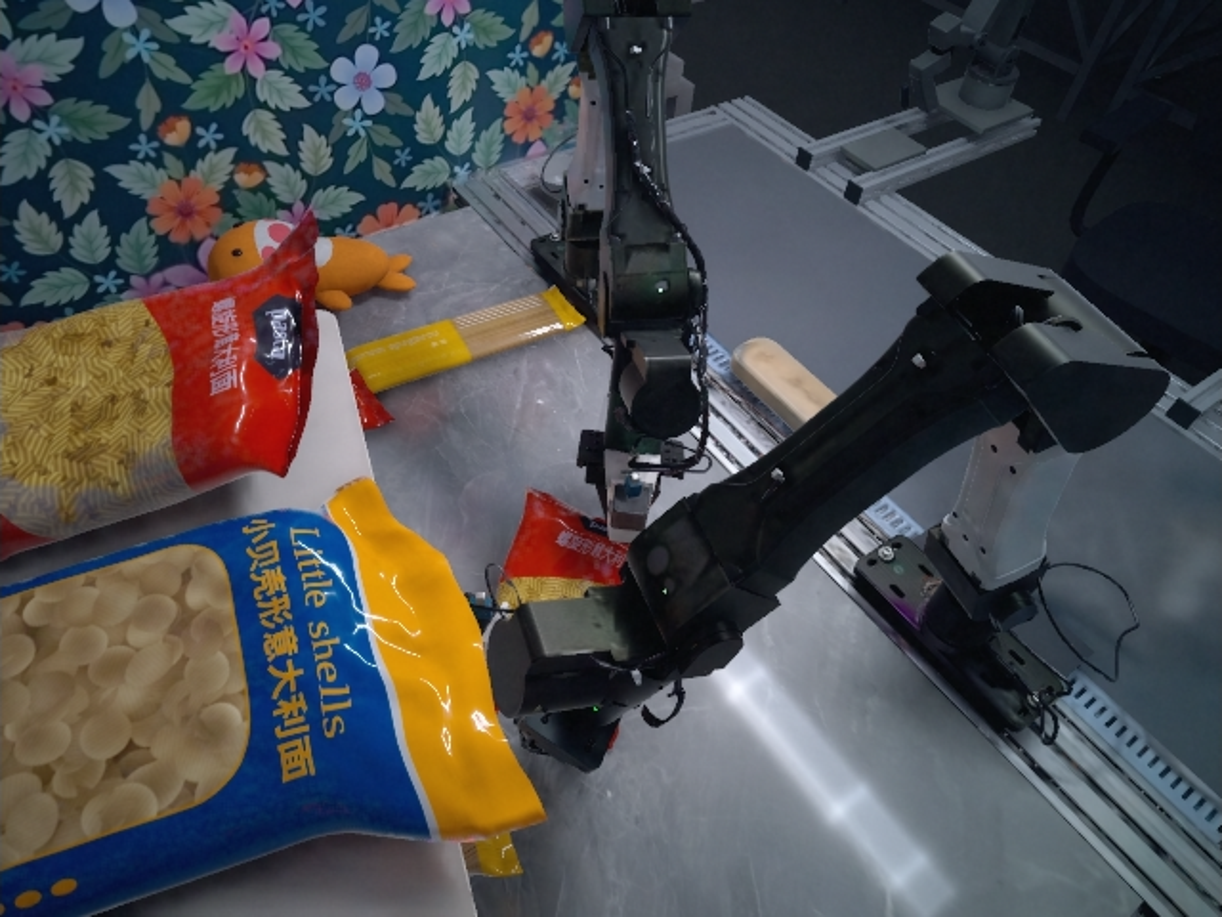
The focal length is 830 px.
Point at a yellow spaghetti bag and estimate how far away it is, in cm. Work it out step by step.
Position in the image: (468, 339)
Opposite edges: (359, 371), (570, 304)
Apparent size = √((570 - 359)² + (371 - 304)²) = 221 px
Actual size ≈ 27.8 cm
Distance = focal length × actual size / apparent size = 830 × 27.8 / 221 = 104.4 cm
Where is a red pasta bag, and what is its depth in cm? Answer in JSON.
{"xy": [241, 400], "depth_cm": 39.5}
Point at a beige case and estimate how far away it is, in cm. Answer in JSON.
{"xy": [797, 388], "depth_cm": 95.8}
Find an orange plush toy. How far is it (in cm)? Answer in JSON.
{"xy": [346, 274], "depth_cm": 102.1}
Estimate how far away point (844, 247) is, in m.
1.22
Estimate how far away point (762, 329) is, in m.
1.09
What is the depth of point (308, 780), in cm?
30.4
